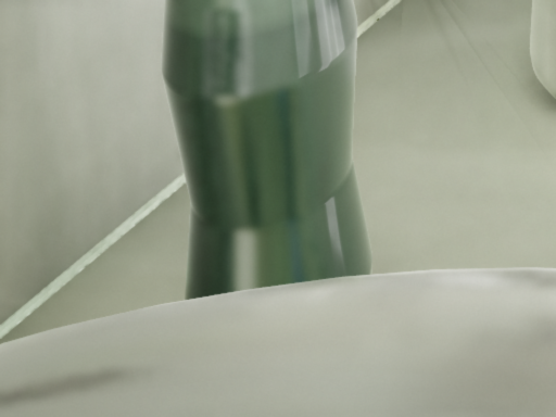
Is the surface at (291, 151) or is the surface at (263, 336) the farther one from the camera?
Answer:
the surface at (291, 151)
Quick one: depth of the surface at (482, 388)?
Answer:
about 15.0 cm
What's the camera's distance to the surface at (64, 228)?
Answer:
about 48.7 cm
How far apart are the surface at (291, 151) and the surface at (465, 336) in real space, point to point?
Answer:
about 23.9 cm
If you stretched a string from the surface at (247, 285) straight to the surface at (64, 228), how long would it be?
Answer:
about 10.2 cm
